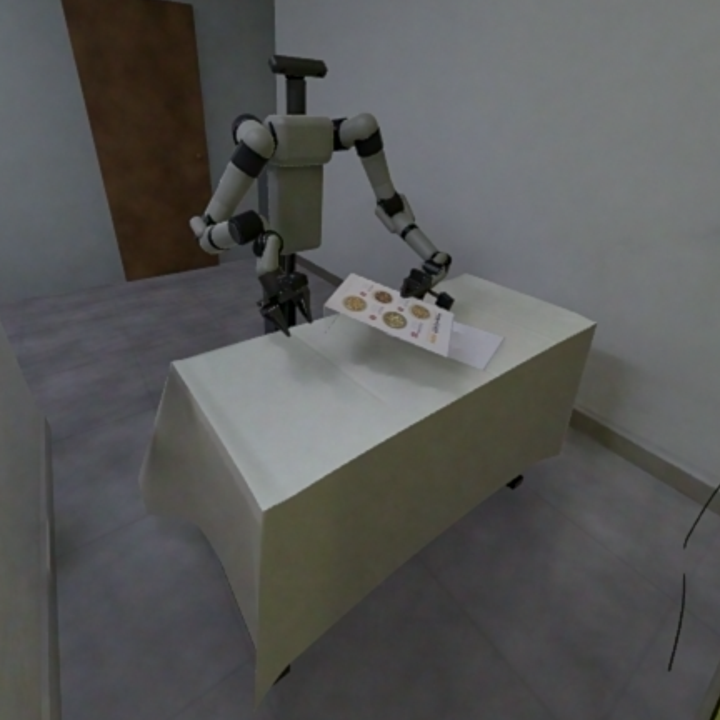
- the depth at the spot at pixel (434, 269)?
- 43.1 inches or so.
- What depth would a depth sensor at the camera report for the spot at pixel (277, 134)?
- Somewhere near 37.4 inches.
- Please determine how far apart the spot at pixel (384, 305) and the white thai food menu stand at (409, 325) are.
- Best guess: 3.4 inches.
- Can you tell me which is farther away, the spot at pixel (269, 277) or the white thai food menu stand at (409, 325)?
- Probably the white thai food menu stand at (409, 325).
- Who's farther from the camera here, the spot at pixel (294, 249) or the spot at pixel (442, 330)?
- The spot at pixel (294, 249) is farther.
- 10 inches: is the spot at pixel (384, 305) farther than that from the camera? Yes or no?
- yes
- I need to know if the spot at pixel (407, 309) is closer than 60 inches to the camera. Yes or no?
- yes
